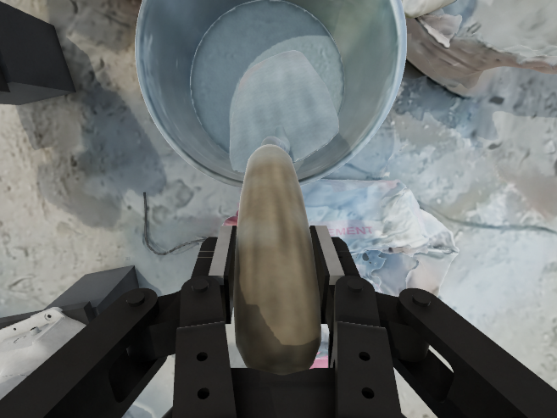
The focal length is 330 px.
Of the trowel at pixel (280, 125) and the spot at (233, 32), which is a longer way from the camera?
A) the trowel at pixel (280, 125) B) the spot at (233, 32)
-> B
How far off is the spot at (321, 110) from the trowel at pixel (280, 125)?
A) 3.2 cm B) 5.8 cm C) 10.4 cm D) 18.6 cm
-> A
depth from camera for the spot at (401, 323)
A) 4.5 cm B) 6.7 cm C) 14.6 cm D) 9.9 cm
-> D
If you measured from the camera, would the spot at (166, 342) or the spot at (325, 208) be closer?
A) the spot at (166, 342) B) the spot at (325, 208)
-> A
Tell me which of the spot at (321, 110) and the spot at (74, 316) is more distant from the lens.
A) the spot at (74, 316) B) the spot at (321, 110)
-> A
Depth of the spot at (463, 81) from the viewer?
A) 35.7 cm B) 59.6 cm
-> B
